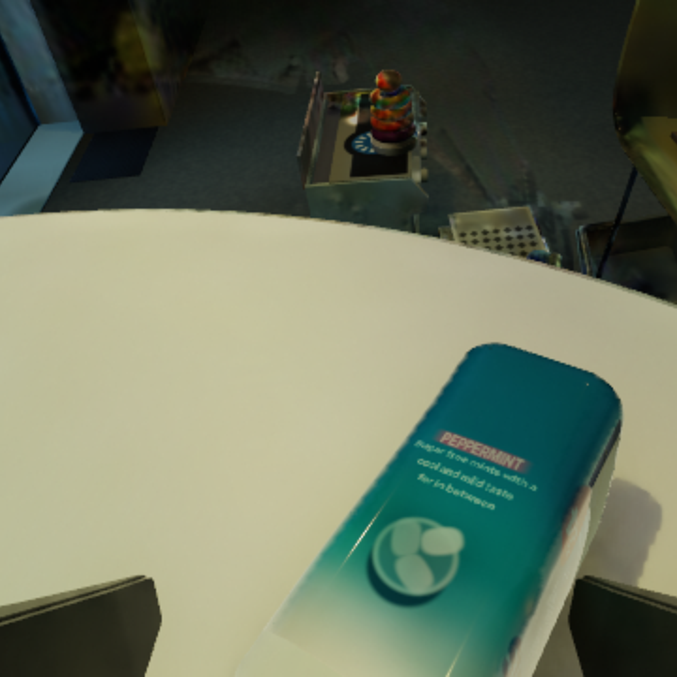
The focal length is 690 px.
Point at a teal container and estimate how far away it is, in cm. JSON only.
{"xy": [414, 580], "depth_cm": 11.9}
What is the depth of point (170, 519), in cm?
20.3
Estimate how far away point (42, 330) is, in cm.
27.1
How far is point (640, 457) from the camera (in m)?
0.201
